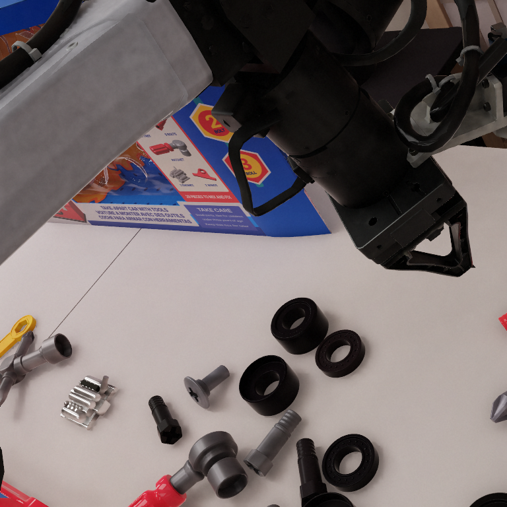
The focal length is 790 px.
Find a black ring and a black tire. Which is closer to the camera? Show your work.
Black ring: pixel (342, 449), depth ≈ 56.4 cm
Black tire: pixel (303, 334), depth ≈ 64.4 cm
Depths: 56.4 < 64.4
Closer to the camera: black ring
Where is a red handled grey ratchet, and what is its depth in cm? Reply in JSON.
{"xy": [230, 474], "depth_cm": 58.1}
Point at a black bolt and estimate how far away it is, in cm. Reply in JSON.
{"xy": [168, 425], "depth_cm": 66.1}
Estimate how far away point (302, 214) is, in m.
0.739
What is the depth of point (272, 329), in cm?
66.4
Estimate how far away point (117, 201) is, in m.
1.024
